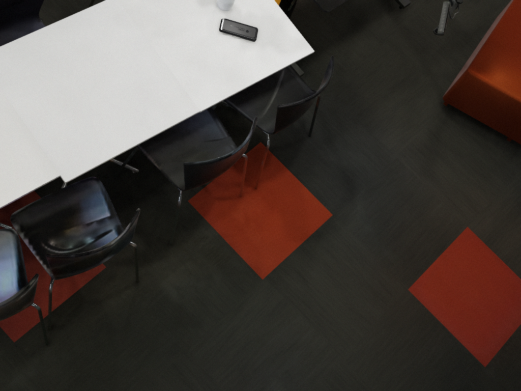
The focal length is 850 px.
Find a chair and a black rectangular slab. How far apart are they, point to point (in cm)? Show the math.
Chair: pixel (197, 147), depth ≈ 444.5 cm
Black rectangular slab: pixel (228, 24), depth ≈ 446.4 cm
Offset in the image plane ≈ 66.8 cm
Depth offset = 446.4 - 444.5 = 1.9 cm
Straight-line distance = √(offset in the image plane² + depth offset²) = √(66.8² + 1.9²) = 66.8 cm
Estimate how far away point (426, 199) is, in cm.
521.8
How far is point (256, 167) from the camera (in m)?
5.013
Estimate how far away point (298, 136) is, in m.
5.174
